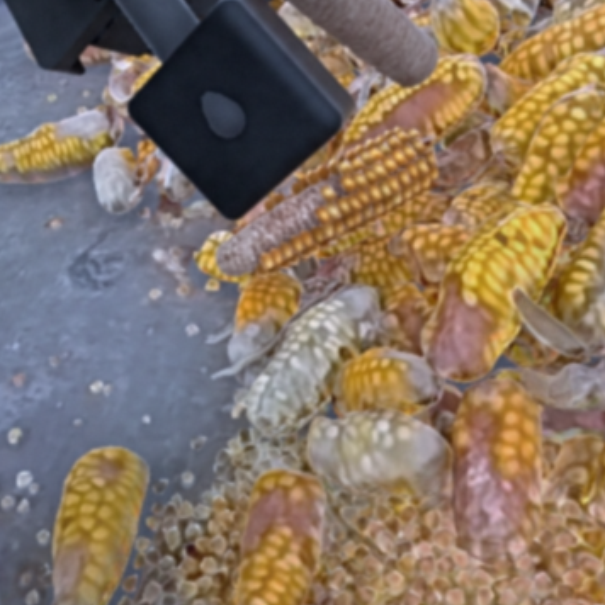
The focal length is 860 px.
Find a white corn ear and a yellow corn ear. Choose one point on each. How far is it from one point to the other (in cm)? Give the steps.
White corn ear: pixel (318, 337), depth ≈ 39.6 cm
Yellow corn ear: pixel (79, 549), depth ≈ 36.3 cm
Difference in the image plane ≈ 13.6 cm
Depth difference = 39.6 - 36.3 = 3.3 cm
Total distance = √(difference in the image plane² + depth difference²) = √(13.6² + 3.3²) = 14.0 cm
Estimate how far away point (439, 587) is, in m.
0.331
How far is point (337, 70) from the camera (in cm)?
53.3
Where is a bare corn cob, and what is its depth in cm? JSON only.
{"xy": [386, 43], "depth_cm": 35.2}
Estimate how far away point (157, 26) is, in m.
0.211
